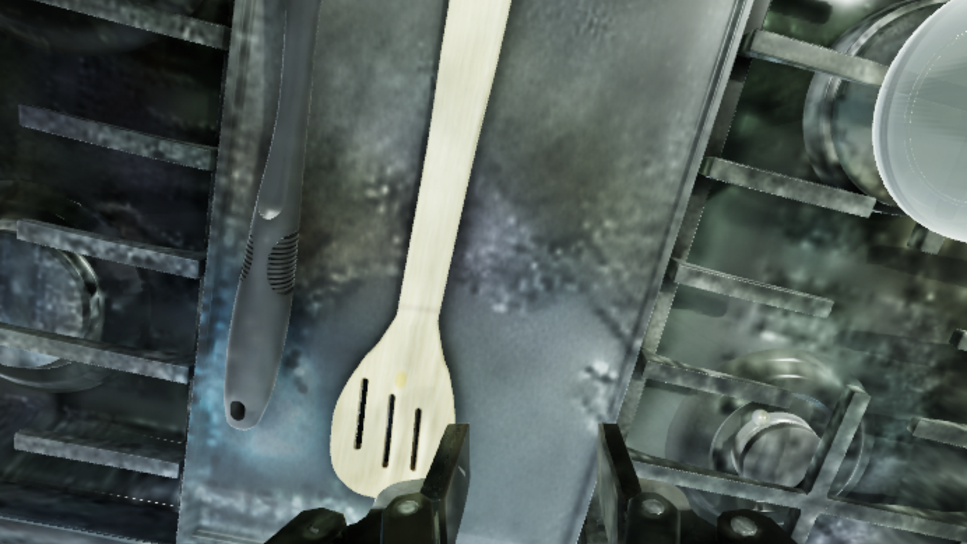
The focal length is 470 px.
Q1. Which direction and how far sideways to align the fingertips with the wooden spatula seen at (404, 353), in inches? Reply in plain English.
A1. Laterally, the wooden spatula lies away from the gripper tips by 2.7 inches to the left.

Q2. What advance is still needed to bring the fingertips level with the black stovetop seen at (57, 343), in inches? Reply in plain English.
A2. Moving straight along its axis, the tool tip reaches the level of the black stovetop seen at (57, 343) after 3.4 inches.

Q3. Please say distance from gripper finger tip until the spot at (130, 139). In inches, please. Reply in plain English.
A3. The separation between the fingertips and the spot at (130, 139) measures 9.1 inches.

